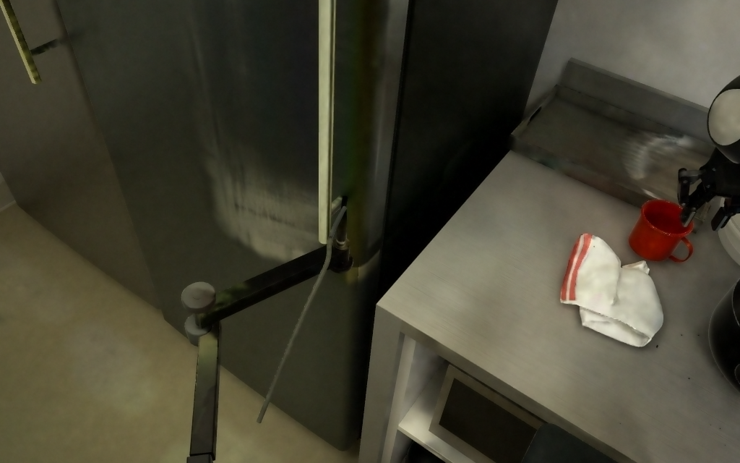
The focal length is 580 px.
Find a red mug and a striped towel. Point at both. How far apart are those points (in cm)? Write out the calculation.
Red mug: at (657, 238), depth ≈ 102.8 cm
Striped towel: at (631, 301), depth ≈ 97.3 cm
Difference in the image plane ≈ 12.7 cm
Depth difference = 102.8 − 97.3 = 5.5 cm
Total distance = √(difference in the image plane² + depth difference²) = √(12.7² + 5.5²) = 13.8 cm
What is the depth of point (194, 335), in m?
0.603
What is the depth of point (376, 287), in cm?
118.6
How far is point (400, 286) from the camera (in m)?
0.999
